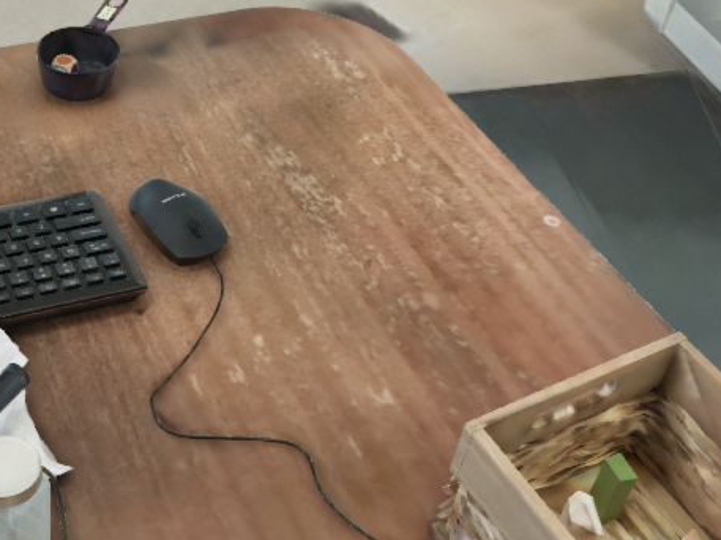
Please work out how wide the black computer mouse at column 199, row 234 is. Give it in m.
0.062
